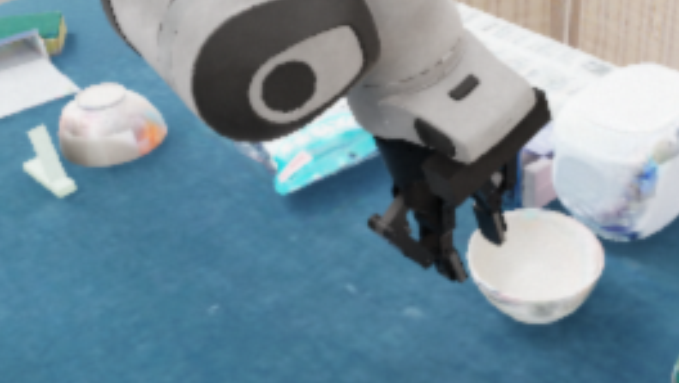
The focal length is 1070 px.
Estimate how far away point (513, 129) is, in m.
0.671
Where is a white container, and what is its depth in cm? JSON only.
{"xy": [651, 145], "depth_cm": 92.7}
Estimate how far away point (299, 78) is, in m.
0.584
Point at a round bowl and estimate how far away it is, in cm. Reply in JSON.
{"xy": [543, 284], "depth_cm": 94.4}
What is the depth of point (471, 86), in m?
0.650
